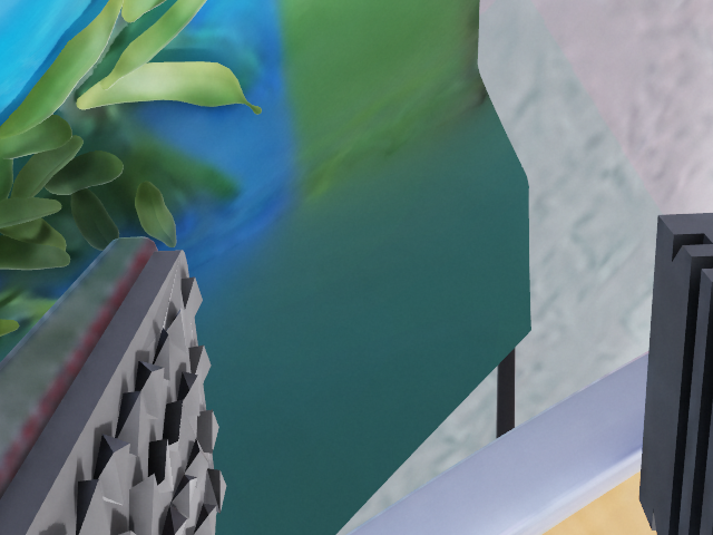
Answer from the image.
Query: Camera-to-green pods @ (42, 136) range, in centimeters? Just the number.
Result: 22.5
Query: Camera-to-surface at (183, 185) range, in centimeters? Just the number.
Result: 25.0
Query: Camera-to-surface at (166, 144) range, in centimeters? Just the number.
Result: 24.3
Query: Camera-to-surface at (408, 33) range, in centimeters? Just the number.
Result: 26.8
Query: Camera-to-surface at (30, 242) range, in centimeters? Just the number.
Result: 24.1
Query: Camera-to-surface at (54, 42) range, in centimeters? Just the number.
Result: 21.9
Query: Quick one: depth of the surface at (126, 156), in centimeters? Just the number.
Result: 24.1
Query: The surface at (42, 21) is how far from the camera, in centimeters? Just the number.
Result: 21.2
